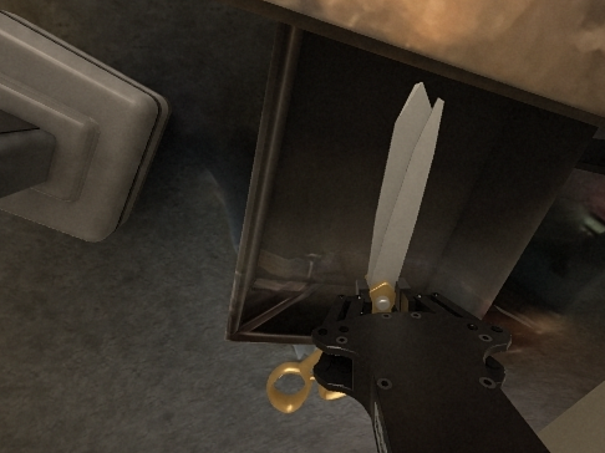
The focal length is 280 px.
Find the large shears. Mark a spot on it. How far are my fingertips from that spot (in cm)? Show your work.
Where the fingertips would meet: pixel (379, 289), depth ≈ 19.7 cm
Large shears: pixel (412, 133), depth ≈ 14.7 cm
Forward = object depth - fingertip depth = 14.7 - 19.7 = -5.0 cm
Right of the fingertips ≈ 0.6 cm
Down from the fingertips ≈ -9.3 cm
Straight-line distance = sqrt(forward^2 + right^2 + down^2) = sqrt((-5.0)^2 + 0.6^2 + (-9.3)^2) = 10.6 cm
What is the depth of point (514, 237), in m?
0.329
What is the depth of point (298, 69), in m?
0.303
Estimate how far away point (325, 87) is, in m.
0.315
